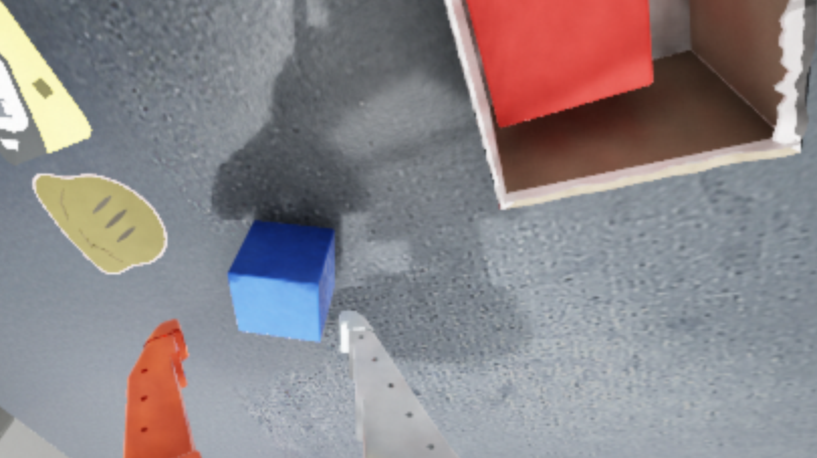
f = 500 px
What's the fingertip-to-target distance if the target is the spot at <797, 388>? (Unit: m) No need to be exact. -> 0.19 m
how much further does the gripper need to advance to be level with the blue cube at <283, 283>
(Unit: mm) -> 5 mm
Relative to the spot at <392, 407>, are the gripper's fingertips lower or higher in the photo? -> Higher
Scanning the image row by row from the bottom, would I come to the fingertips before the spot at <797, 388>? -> No
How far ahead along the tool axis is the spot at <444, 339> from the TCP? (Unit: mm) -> 30 mm
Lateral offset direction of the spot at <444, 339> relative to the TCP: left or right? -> Right
